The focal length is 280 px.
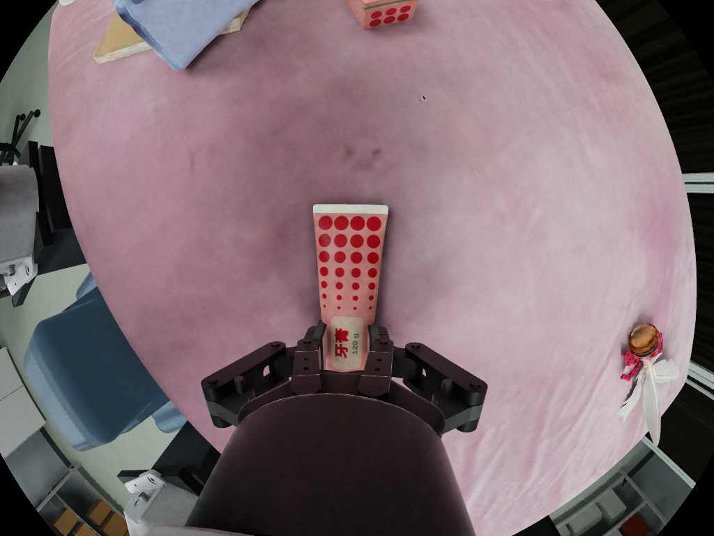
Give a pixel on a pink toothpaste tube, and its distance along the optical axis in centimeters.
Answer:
[359,247], 18.3 centimeters

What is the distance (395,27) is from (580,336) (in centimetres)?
33.2

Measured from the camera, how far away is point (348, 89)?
17.5cm

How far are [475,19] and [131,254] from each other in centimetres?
37.8

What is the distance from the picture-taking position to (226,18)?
0.466 feet

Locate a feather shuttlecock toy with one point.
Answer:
(641, 344)

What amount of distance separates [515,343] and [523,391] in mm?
62

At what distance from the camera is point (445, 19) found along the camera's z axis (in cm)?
16.1

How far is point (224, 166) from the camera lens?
0.185 m

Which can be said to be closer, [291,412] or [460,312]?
[291,412]

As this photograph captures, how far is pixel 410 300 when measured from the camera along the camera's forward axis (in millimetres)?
203

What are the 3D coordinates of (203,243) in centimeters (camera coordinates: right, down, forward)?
(-12.0, -1.9, 19.5)

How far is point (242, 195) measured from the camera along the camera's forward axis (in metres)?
0.189

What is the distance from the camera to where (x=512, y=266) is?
0.652 feet

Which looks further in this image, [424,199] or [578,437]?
[578,437]

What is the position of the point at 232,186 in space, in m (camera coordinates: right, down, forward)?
(-0.093, -0.061, 0.188)

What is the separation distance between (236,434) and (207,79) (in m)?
0.248

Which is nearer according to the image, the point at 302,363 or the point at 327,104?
the point at 302,363

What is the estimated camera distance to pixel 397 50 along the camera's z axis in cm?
16.9
